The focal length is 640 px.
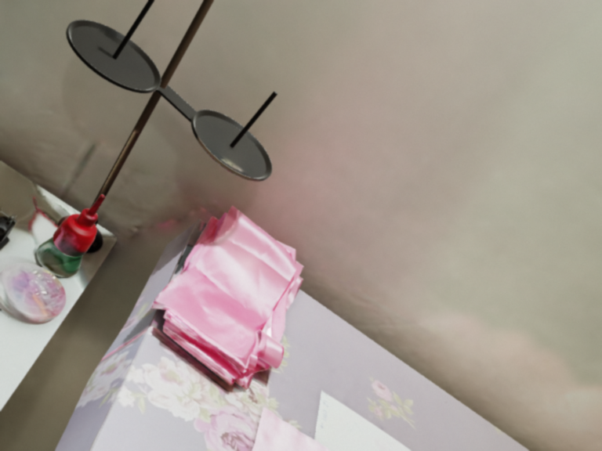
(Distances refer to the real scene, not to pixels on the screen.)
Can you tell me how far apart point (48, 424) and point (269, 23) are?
0.929 m

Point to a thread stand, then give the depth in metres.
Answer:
[108,47], 0.808 metres

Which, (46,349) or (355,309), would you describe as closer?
(355,309)

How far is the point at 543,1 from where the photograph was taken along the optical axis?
0.790m

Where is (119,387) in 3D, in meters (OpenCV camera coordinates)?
(-0.179, 0.159, 0.631)

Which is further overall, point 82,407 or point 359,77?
point 359,77

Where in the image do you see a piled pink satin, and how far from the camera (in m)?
(248, 380), 0.740 m

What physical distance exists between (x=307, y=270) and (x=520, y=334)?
0.368 meters

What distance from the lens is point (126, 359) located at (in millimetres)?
674

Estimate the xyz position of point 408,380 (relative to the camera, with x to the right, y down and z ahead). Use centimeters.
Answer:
(16.5, 23.8, 98.3)

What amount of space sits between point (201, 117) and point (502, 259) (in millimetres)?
503

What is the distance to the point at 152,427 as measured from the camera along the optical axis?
24.38 inches

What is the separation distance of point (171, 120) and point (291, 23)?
225 millimetres

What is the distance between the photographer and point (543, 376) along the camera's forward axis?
1095 millimetres

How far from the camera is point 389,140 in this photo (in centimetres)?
90.4

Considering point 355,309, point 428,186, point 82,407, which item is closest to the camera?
point 82,407

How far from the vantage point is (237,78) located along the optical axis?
880mm

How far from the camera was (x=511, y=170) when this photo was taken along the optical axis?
90.8cm

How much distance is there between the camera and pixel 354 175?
3.075 ft
